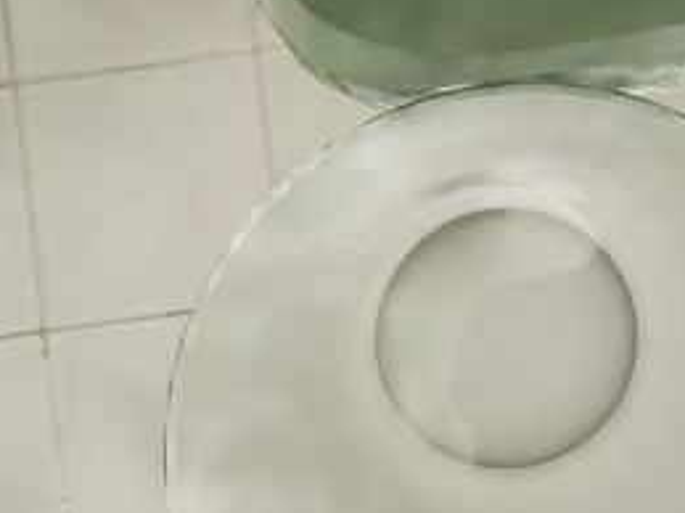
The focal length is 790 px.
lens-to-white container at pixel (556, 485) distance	304 mm.
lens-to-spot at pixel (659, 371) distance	288 mm.
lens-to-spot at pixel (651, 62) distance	135 mm.
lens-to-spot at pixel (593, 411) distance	333 mm.
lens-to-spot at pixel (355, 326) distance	307 mm.
